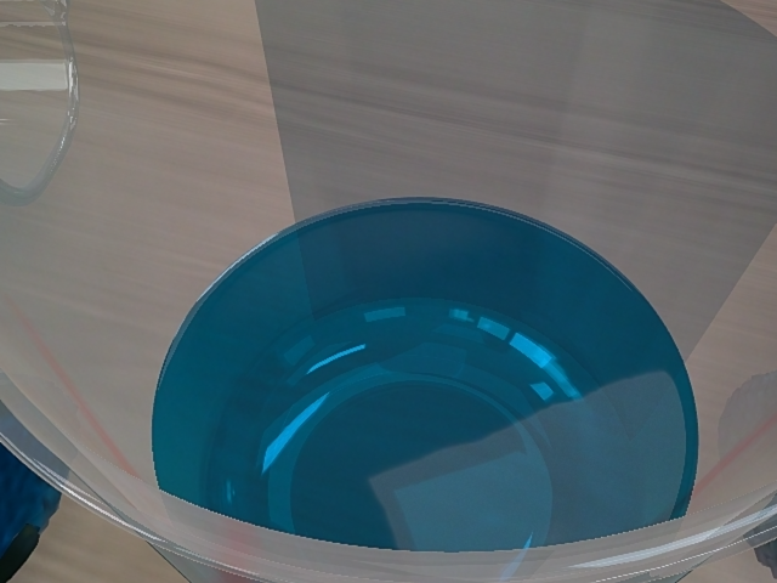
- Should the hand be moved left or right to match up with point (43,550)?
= left
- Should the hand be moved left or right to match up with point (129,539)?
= left
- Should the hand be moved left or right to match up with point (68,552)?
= left
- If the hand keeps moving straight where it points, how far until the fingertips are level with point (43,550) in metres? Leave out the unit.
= 0.006
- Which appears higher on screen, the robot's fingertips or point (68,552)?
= the robot's fingertips
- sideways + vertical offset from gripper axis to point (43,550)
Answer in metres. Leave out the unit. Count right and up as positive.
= -0.062, -0.031
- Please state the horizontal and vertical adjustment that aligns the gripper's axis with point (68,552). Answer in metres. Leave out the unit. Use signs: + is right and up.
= -0.057, -0.031
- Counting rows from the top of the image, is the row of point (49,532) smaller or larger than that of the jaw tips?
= larger
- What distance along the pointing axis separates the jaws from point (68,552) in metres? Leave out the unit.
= 0.006
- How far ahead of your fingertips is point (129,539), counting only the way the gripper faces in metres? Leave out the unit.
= 0.008
